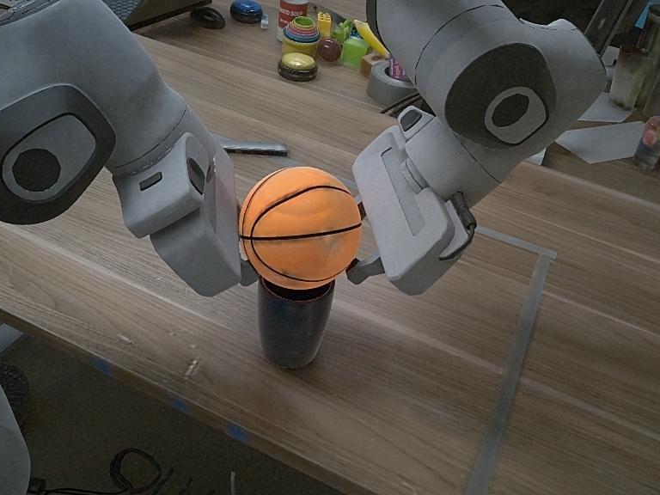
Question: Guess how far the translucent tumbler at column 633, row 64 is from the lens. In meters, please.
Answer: Somewhere near 1.481 metres.

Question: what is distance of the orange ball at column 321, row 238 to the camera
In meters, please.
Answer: Maybe 0.619 metres.

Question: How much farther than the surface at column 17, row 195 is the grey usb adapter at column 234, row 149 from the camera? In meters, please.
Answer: Around 0.600 metres, I think.

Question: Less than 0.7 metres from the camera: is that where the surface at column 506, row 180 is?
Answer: Nope.

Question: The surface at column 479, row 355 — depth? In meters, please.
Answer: Maybe 0.808 metres.

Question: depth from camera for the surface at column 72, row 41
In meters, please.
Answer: Roughly 0.495 metres from the viewpoint.

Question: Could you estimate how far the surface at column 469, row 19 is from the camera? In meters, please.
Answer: 0.520 metres from the camera.

